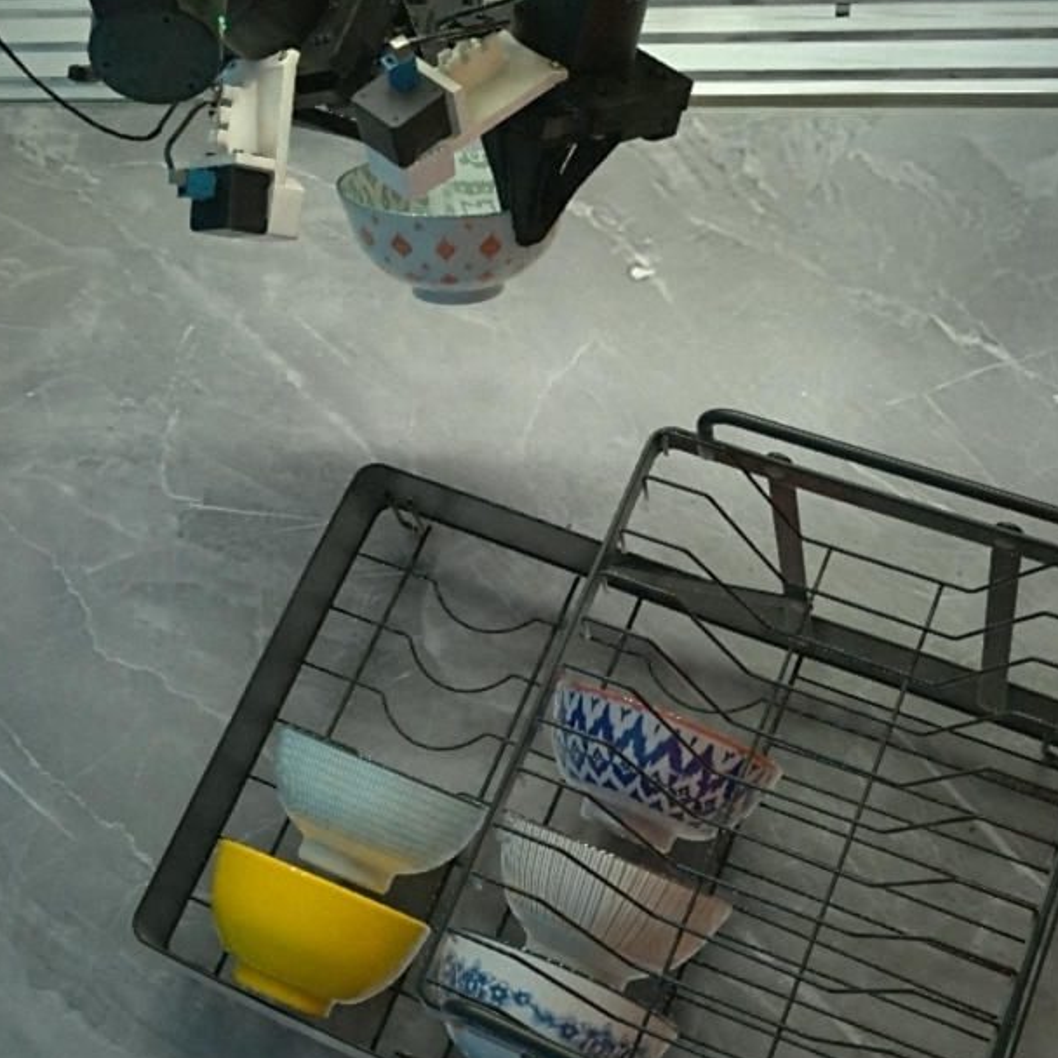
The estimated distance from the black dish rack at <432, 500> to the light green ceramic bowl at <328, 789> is 19.5 cm.
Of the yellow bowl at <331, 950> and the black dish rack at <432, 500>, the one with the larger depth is the black dish rack.
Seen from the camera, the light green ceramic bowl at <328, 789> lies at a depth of 92.2 cm.
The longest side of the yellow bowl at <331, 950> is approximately 9.6 cm.
